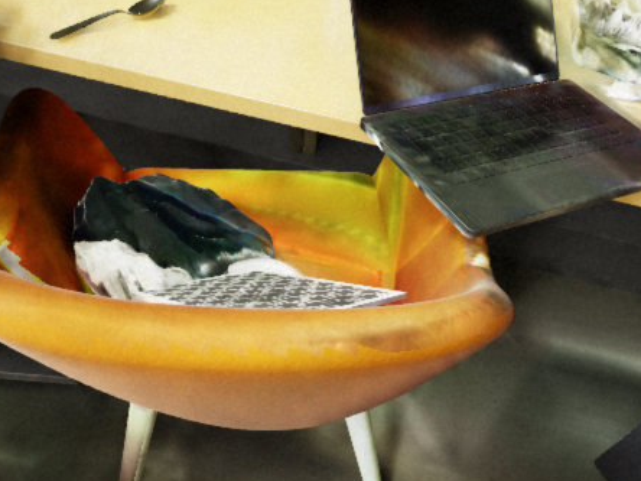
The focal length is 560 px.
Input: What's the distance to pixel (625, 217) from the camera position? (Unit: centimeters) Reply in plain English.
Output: Looks like 132.1 centimeters.
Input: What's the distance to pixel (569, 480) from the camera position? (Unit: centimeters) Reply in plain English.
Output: Looks like 111.8 centimeters.
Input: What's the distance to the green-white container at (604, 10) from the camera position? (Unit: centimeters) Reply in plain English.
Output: Looks like 77.3 centimeters.
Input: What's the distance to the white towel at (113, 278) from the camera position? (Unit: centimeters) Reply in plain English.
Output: Looks like 71.1 centimeters.
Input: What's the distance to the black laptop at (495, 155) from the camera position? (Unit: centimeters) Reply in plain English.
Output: Looks like 58.7 centimeters.
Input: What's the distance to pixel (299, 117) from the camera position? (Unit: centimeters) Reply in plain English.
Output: Looks like 64.1 centimeters.
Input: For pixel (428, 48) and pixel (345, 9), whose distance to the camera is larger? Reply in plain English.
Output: I'd go with pixel (345, 9).
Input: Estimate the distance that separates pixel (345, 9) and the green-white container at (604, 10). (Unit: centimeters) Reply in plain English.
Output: That's roughly 36.5 centimeters.
